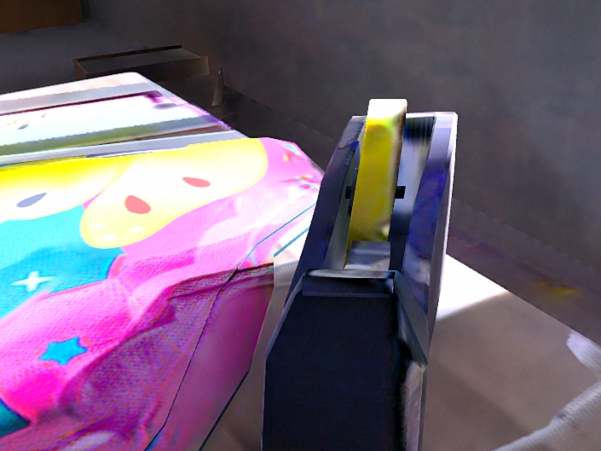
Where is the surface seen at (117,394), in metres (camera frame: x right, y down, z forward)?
(-0.090, 0.082, 0.364)

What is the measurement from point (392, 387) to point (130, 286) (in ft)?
0.712

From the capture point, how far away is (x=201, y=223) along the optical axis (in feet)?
1.736

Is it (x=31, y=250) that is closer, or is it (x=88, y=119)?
(x=31, y=250)

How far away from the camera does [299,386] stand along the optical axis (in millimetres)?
299

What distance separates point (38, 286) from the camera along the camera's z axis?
0.458 metres

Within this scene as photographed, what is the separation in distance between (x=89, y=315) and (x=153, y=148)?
26.8 cm

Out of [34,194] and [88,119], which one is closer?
[34,194]

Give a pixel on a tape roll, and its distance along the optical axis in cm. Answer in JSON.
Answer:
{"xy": [387, 135], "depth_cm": 35.5}

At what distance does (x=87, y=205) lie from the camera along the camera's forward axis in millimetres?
561

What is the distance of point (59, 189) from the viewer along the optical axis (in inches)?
23.21

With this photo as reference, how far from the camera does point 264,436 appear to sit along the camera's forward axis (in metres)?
0.315

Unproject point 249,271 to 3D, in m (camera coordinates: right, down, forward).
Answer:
(-0.032, 0.029, 0.470)

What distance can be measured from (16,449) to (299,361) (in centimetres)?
14.0

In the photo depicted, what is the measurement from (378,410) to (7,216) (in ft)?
1.183

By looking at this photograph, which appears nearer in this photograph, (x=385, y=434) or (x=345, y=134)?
(x=385, y=434)

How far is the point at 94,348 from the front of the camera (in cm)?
39.9

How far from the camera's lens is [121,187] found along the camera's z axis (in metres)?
0.591
